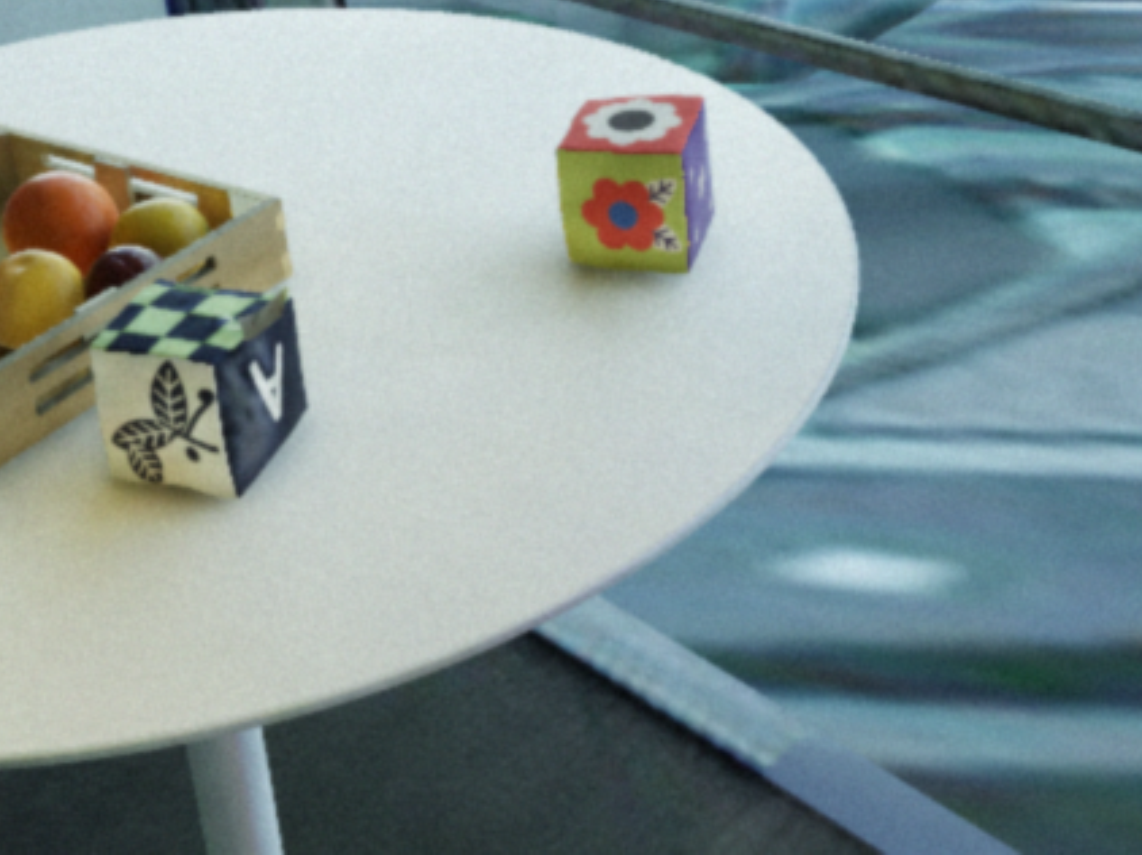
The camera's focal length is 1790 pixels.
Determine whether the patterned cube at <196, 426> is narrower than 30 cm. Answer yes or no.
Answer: Yes
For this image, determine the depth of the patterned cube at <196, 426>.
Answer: 89.7 cm
